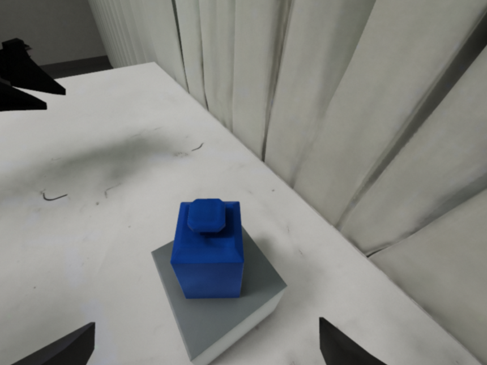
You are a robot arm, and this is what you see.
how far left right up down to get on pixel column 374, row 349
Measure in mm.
right by 155, then down by 113

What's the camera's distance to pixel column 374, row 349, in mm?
212

